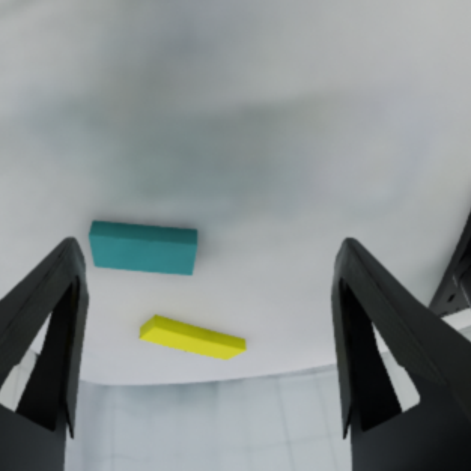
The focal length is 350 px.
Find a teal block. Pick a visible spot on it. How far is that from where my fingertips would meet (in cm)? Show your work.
Where the fingertips would meet: pixel (208, 256), depth: about 10.7 cm
Teal block: pixel (175, 255), depth: about 20.2 cm
Ahead = object depth - fingertip depth = 20.2 - 10.7 = 9.5 cm
Right of the fingertips: about -1.9 cm
Down from the fingertips: about 1.6 cm
Total distance = sqrt(ahead^2 + right^2 + down^2) = sqrt(9.5^2 + (-1.9)^2 + 1.6^2) = 9.8 cm
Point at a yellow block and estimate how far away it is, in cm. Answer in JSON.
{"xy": [158, 333], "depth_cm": 27.7}
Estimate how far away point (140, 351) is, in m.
0.338
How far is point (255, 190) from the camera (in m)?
0.185
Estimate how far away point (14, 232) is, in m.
0.209
